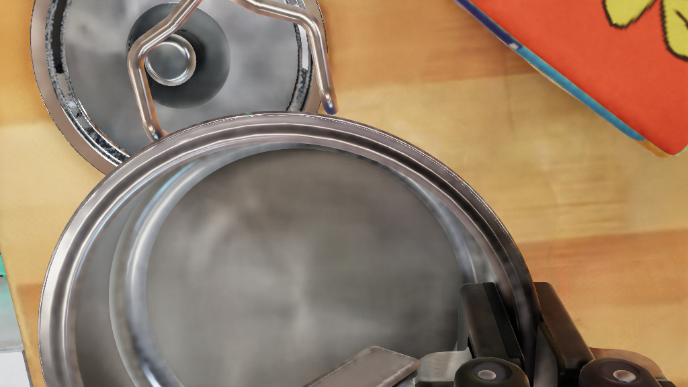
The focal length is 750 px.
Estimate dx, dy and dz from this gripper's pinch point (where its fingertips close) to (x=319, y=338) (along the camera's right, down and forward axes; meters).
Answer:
(-0.041, 0.007, 0.012)

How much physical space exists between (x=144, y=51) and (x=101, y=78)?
0.13 meters

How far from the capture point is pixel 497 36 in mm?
182

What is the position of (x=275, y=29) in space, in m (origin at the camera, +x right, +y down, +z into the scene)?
(-0.023, -0.054, 0.251)

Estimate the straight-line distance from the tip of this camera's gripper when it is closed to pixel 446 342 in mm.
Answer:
17

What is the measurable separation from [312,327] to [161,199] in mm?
46

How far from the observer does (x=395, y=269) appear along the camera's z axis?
0.17 m

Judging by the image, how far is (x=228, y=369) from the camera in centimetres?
18.2

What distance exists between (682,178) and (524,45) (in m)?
0.12

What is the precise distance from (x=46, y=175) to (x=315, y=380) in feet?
0.63

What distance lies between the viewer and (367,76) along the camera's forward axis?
0.843 feet

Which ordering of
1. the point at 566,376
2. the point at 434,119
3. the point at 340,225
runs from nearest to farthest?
1. the point at 566,376
2. the point at 340,225
3. the point at 434,119

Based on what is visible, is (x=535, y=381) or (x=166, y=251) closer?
(x=535, y=381)

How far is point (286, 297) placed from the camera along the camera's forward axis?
176mm

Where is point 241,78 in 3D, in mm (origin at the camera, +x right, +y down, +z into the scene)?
(-35, -39, 254)

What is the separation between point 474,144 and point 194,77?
0.10 m

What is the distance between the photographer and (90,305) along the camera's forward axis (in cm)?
16.0

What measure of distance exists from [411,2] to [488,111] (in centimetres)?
4.5

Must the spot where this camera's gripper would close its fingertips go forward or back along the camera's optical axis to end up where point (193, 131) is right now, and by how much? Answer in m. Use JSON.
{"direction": "back", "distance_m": 0.030}

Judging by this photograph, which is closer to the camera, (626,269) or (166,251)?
(166,251)

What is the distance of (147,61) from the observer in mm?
240

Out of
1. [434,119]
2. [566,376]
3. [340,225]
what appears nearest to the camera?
[566,376]

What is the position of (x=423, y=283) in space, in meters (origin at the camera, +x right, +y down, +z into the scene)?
(0.018, 0.021, 0.173)

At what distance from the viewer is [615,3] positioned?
17.4 centimetres

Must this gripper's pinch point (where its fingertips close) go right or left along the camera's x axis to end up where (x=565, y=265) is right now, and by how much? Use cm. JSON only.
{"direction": "right", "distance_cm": 4.5}

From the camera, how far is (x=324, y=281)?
0.17 metres

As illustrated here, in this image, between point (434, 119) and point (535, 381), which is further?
point (434, 119)
